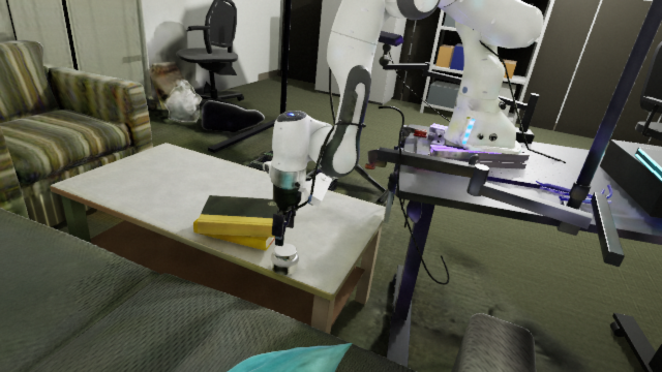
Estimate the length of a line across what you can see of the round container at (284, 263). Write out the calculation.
Physical size ≈ 7.3 cm
Endpoints: (271, 263), (297, 264)
Size in the image = √((297 - 271)² + (264 - 263)²) = 26 px
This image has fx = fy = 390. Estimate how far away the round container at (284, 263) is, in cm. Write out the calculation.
Distance = focal length · physical size / size in the image = 390 · 7.3 / 26 = 109.5 cm
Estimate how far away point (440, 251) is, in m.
2.07
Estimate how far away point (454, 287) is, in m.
1.82
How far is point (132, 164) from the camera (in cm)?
162.0
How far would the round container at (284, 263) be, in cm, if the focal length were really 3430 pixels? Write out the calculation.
Distance = focal length · physical size / size in the image = 3430 · 7.3 / 26 = 963.0 cm
